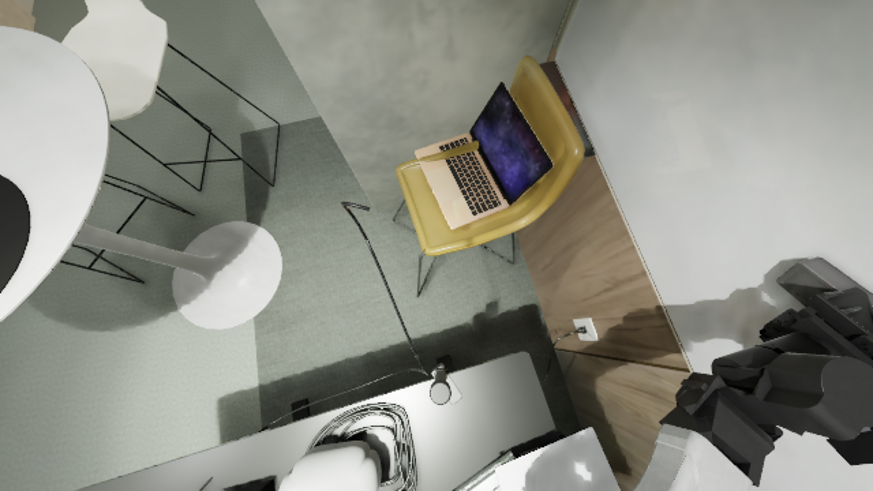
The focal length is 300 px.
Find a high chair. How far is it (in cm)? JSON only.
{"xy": [132, 81], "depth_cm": 110.7}
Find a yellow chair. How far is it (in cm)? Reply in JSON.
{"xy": [542, 97], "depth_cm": 79.0}
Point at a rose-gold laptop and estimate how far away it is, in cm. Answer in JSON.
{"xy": [479, 197], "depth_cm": 96.8}
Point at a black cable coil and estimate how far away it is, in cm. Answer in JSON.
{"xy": [353, 415], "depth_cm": 60.5}
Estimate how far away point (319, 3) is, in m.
0.659
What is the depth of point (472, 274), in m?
1.653
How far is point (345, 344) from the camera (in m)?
1.569
